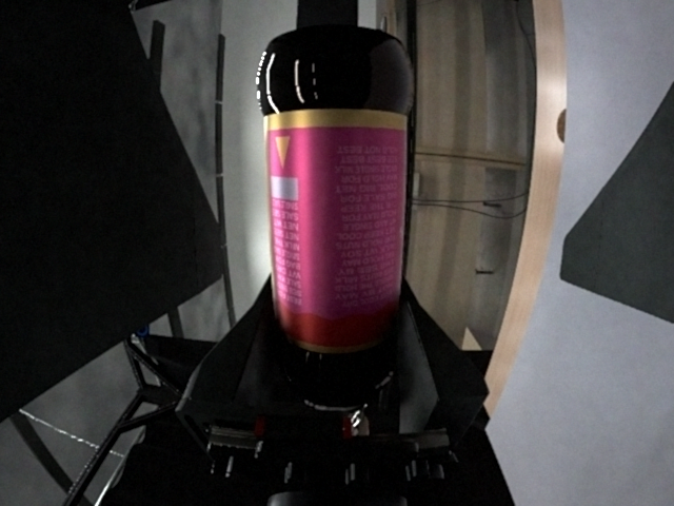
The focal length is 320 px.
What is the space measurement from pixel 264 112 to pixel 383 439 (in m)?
0.126

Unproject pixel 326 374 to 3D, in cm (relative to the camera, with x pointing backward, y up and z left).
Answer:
(-13.4, -5.4, 0.4)

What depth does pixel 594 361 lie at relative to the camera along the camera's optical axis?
263 mm

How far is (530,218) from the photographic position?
45.5cm

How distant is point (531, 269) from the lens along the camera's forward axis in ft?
1.479

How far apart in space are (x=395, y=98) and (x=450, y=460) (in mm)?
154

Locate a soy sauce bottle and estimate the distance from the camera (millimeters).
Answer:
(334, 189), 108 millimeters

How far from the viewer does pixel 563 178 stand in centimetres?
33.5

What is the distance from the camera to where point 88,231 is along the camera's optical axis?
2.9 centimetres

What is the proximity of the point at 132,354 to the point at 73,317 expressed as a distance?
1654mm

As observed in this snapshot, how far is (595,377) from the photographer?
0.840ft

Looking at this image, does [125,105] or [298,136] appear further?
[298,136]

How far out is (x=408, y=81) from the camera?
0.347ft

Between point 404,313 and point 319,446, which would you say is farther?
point 404,313

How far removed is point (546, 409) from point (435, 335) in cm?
37.8

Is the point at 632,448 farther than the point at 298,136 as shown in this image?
Yes

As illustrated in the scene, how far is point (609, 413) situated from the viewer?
22.0 cm

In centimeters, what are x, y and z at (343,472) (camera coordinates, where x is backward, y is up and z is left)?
(-8.8, -7.3, -0.2)
